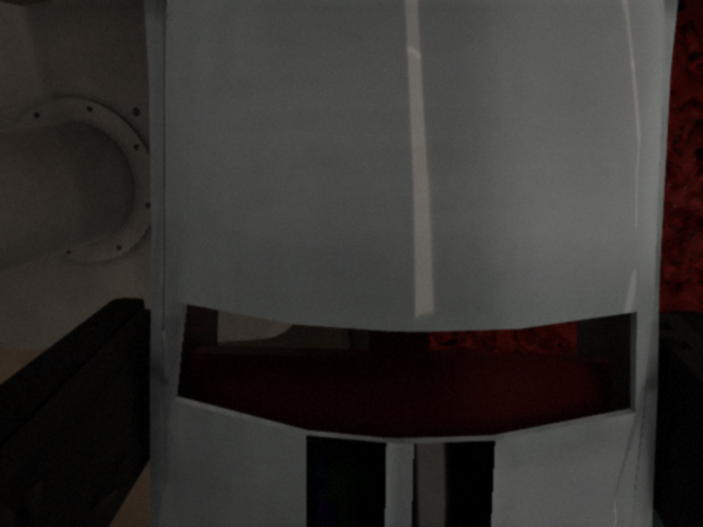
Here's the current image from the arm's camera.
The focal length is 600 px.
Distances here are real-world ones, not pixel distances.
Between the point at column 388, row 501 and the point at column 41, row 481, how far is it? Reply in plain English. A string stretched from the point at column 41, row 481 to the point at column 388, row 501 would measure 2.9 centimeters.
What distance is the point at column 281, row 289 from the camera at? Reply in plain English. In this image, the depth of the point at column 281, row 289 is roughly 4.5 centimeters.
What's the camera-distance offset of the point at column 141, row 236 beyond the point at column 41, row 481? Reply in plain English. The offset in depth of the point at column 141, row 236 relative to the point at column 41, row 481 is 88.2 centimeters.
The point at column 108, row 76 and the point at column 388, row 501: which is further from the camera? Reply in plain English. Comparing the point at column 388, row 501 and the point at column 108, row 76, the more distant object is the point at column 108, row 76.
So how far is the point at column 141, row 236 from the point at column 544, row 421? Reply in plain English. As the crow flies, the point at column 141, row 236 to the point at column 544, row 421 is 93.2 centimeters.
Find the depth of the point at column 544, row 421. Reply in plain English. In this image, the depth of the point at column 544, row 421 is roughly 6.0 centimeters.
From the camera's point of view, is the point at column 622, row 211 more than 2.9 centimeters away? Yes
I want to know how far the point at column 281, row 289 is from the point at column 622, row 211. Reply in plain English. Between the point at column 281, row 289 and the point at column 622, row 211, the distance is 2.6 centimeters.
